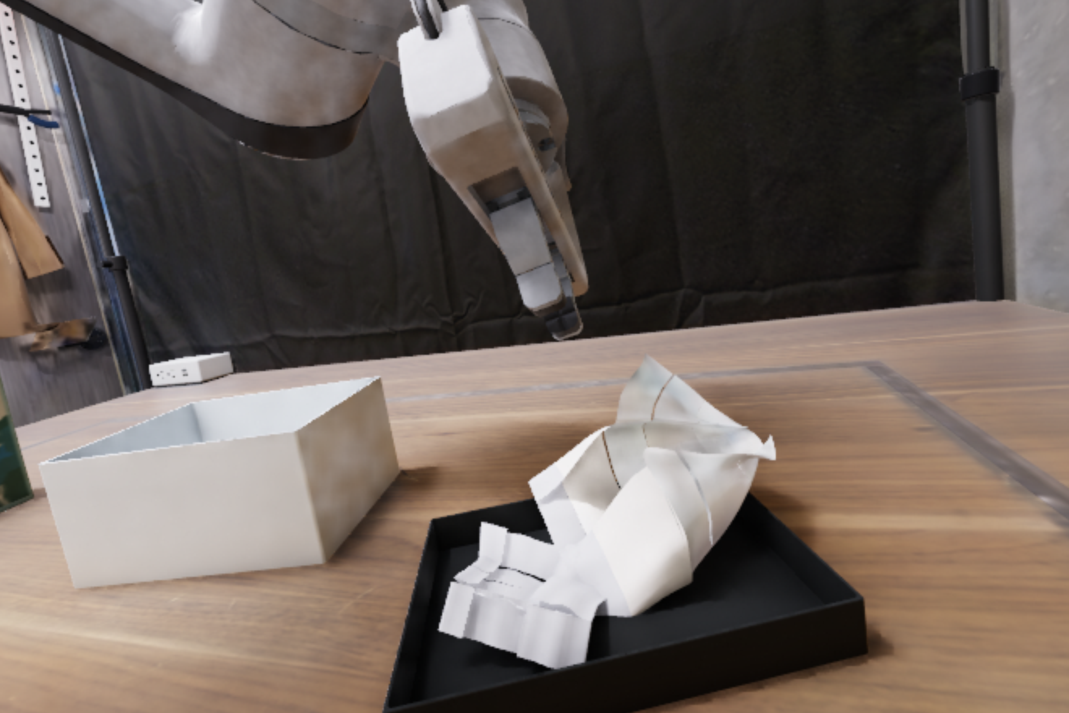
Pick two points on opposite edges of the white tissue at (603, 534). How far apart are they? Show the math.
Physical span ≈ 15.8 cm
Endpoints: (495, 646), (721, 413)
Span in pixels = √((721 - 495)² + (646 - 413)²) = 325 px
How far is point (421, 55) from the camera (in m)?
0.187
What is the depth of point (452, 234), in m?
0.839
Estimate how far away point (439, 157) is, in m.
0.182
